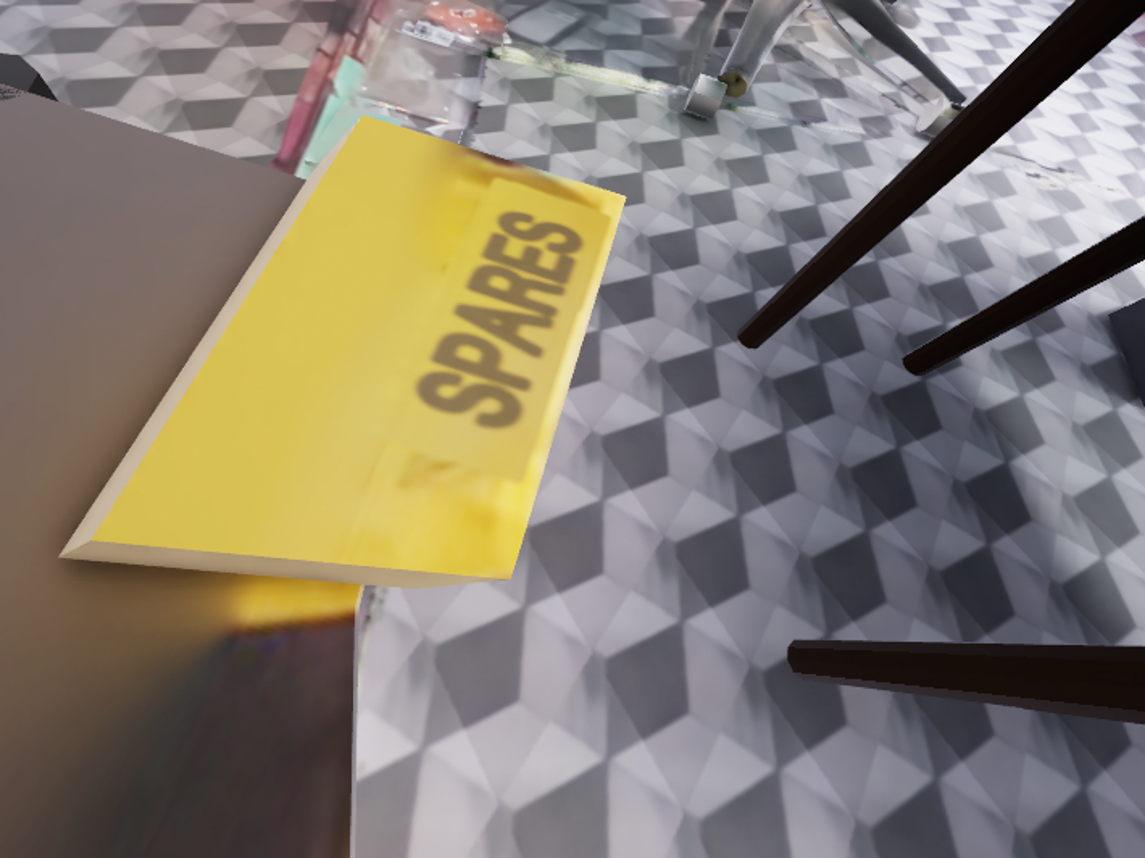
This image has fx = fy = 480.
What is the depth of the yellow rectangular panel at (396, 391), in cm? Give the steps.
True size ≈ 8.3 cm
Edges: (204, 334), (553, 439)
Size in the image = √((553 − 204)² + (439 − 334)²) = 364 px
Depth = focal length × true size / size in the image = 480 × 8.3 / 364 = 10.9 cm
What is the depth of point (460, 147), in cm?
14.5
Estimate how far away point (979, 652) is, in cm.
23.8
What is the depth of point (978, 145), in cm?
29.1
